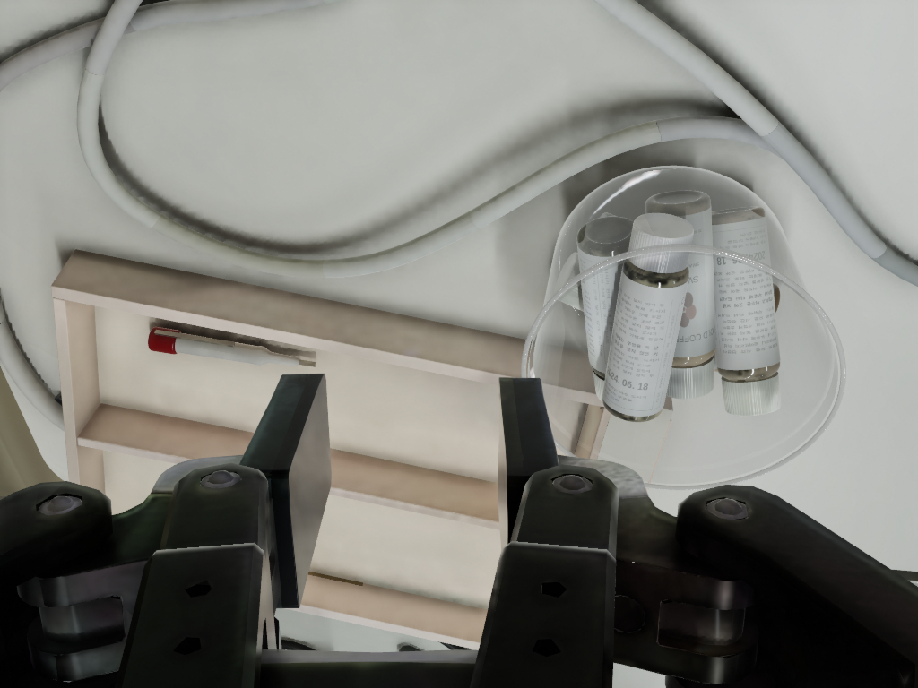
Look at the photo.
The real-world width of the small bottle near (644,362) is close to 0.9 inches.
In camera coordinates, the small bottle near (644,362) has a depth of 14.4 inches.
